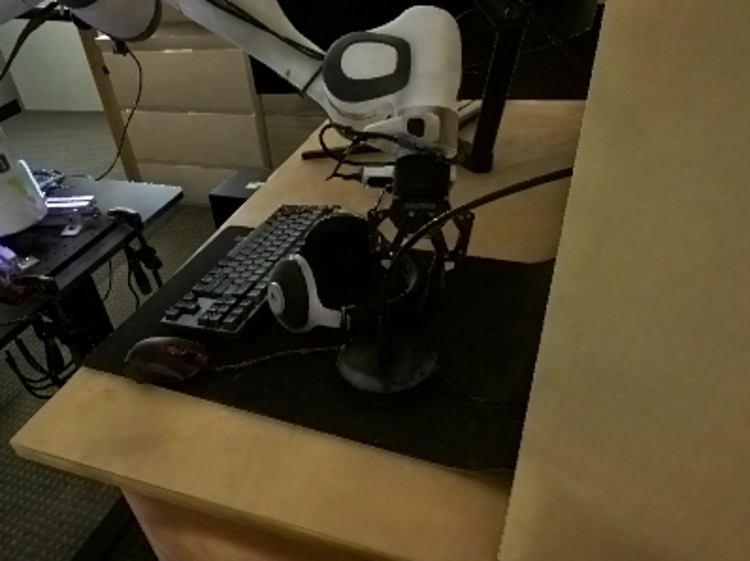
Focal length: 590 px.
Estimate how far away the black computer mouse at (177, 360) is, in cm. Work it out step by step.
True span ≈ 11.1 cm
Edge pixels: (124, 360), (209, 360)
Apparent span = 209 − 124 = 85 px
Distance = focal length × true span / apparent span = 590 × 11.1 / 85 = 77.0 cm
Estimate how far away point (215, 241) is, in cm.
102.6
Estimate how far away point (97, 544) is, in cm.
140.5
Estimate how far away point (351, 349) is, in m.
0.728
